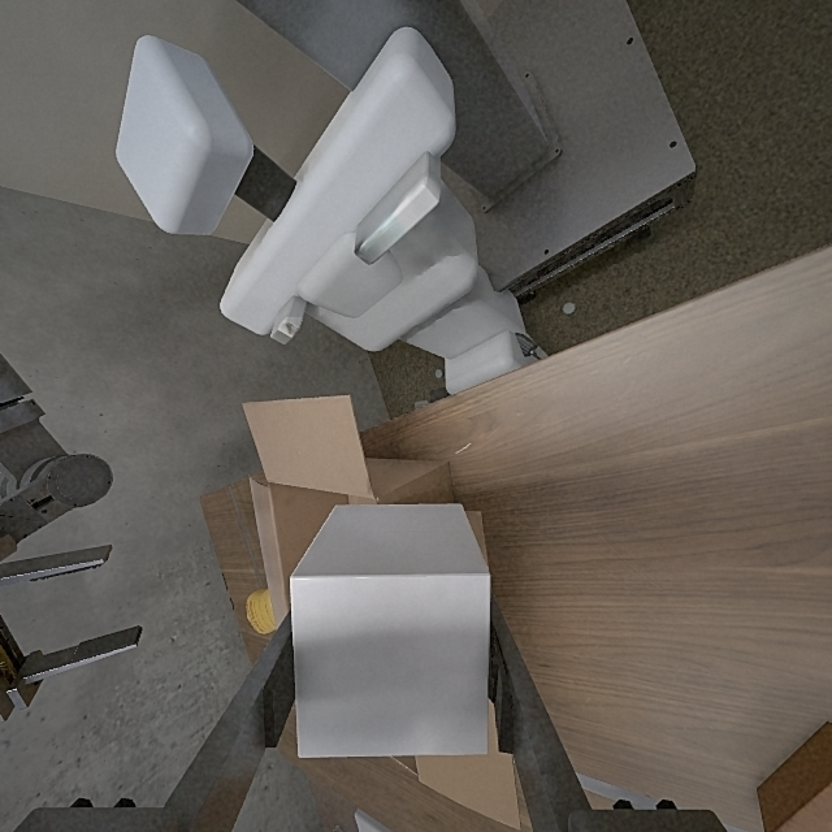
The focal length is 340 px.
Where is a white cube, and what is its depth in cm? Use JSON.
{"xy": [377, 642], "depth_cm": 11.1}
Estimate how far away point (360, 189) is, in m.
0.44
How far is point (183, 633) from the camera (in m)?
0.86
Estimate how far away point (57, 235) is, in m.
0.90
